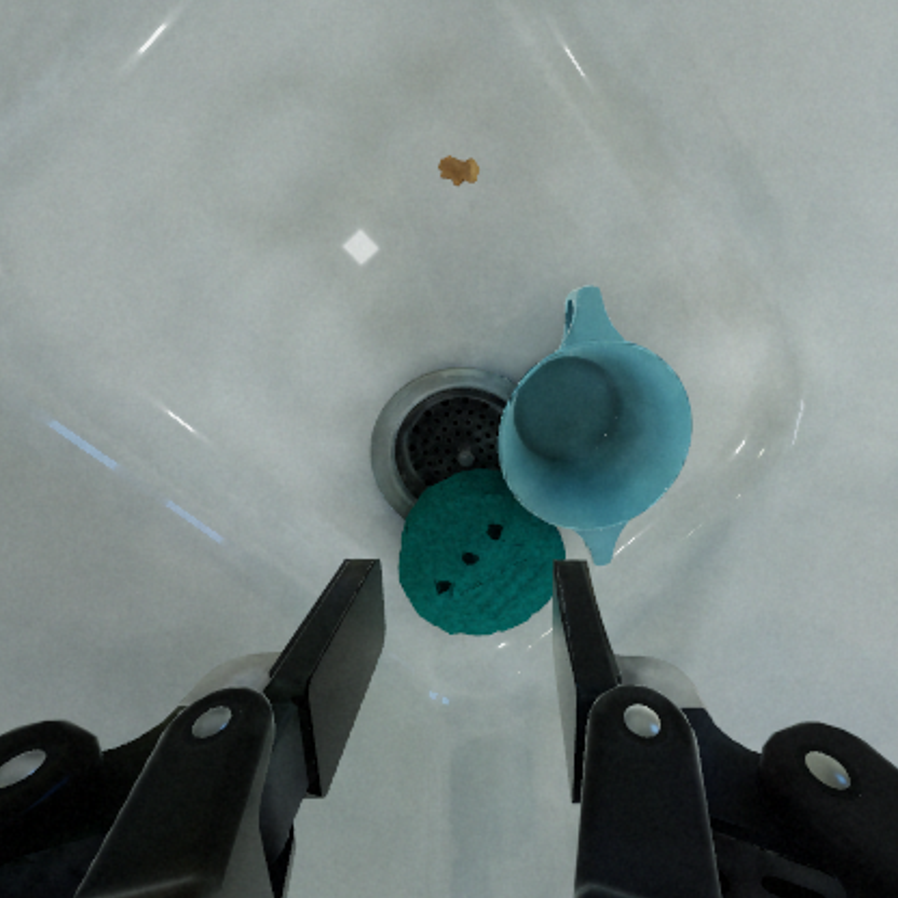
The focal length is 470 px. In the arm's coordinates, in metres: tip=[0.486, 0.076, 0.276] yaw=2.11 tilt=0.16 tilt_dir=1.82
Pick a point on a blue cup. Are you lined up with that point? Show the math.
Blue cup: pixel (611, 413)
Spot straight below the gripper: (448, 398)
Gap right in the picture ≈ 0.098 m
Gap up in the picture ≈ -0.008 m
Picture right, in the arm's axes = (cos(yaw), sin(yaw)) = (cos(2.11), sin(2.11)) = (-0.513, 0.858)
Picture up, in the arm's axes = (-sin(yaw), cos(yaw)) = (-0.858, -0.513)
Move = gap right * picture right + gap up * picture up = 0.098 * (-0.513, 0.858) + (-0.008) * (-0.858, -0.513) = (-0.043, 0.088) m
Target = tip + move = (0.486, 0.076) + (-0.043, 0.088) = (0.443, 0.164) m
Distance to move = sqrt((-0.043)^2 + 0.088^2) = 0.098 m
Lined up (within 0.02 m)? 0.098 >= 0.02, so no
